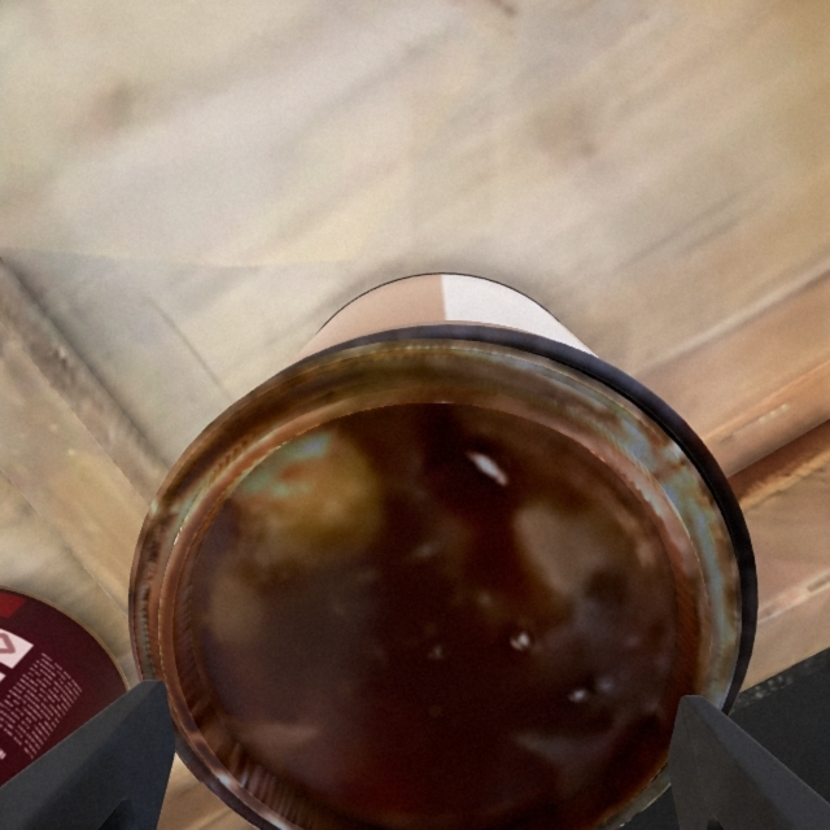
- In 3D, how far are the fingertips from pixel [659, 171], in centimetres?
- about 18.5 cm
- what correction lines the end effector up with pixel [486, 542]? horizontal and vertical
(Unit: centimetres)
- 1.1 cm to the right, 1.2 cm up
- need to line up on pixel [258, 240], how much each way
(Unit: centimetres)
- 5.6 cm to the left, 3.7 cm up
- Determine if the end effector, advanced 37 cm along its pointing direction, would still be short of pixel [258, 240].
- no
